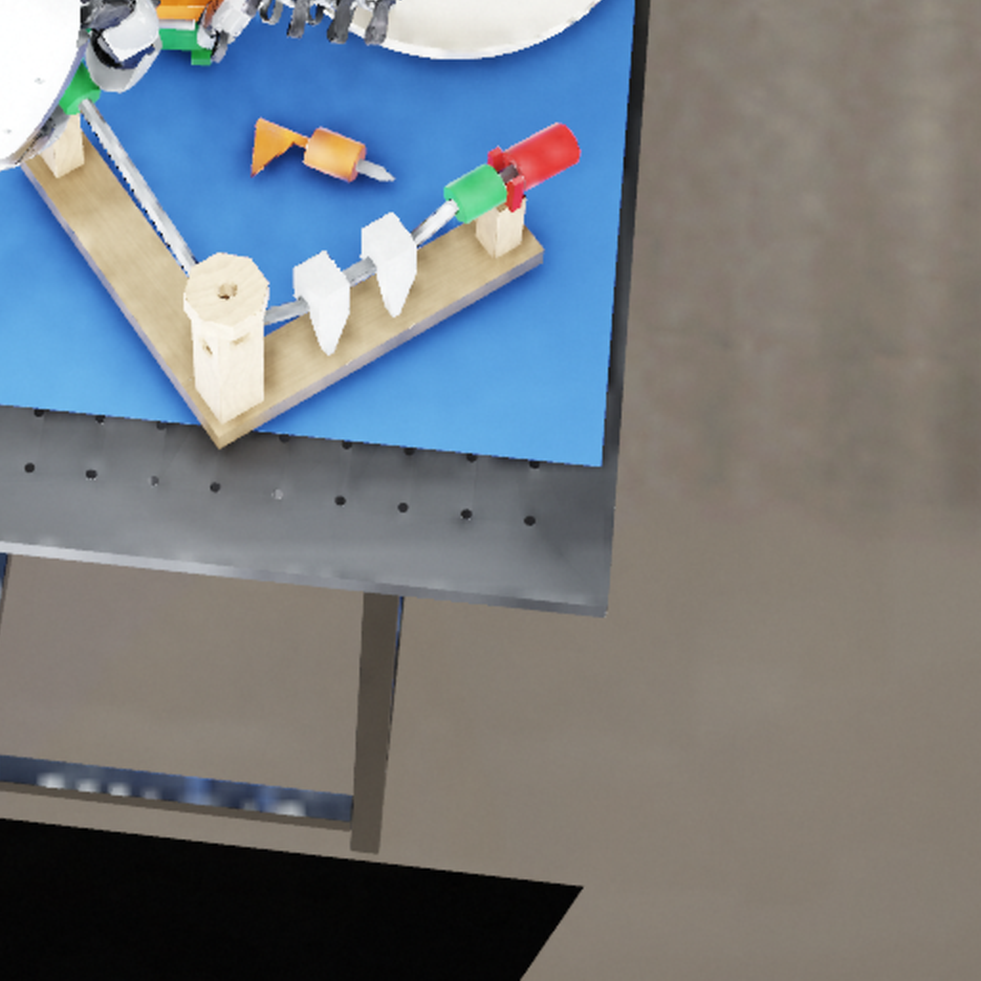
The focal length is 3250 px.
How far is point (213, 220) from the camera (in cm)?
162.4
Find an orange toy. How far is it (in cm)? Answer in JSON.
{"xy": [322, 157], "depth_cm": 162.0}
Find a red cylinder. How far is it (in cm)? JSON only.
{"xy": [551, 144], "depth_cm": 153.6}
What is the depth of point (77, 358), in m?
1.589
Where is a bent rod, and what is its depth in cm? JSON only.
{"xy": [463, 196], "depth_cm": 152.5}
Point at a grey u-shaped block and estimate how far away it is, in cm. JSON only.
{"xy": [402, 264], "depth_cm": 152.5}
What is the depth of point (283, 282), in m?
1.605
